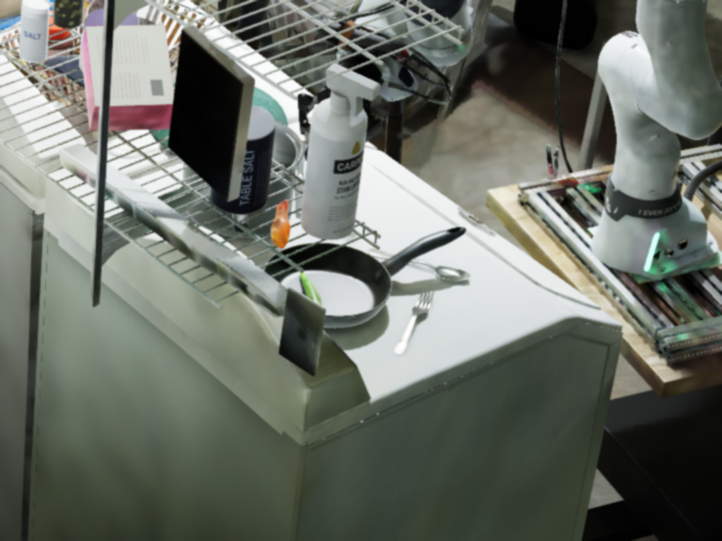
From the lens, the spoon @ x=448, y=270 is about 444 cm away.
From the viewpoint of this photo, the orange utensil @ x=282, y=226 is 393 cm away.
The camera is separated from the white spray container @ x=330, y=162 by 386 cm.
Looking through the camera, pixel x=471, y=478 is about 443 cm away.
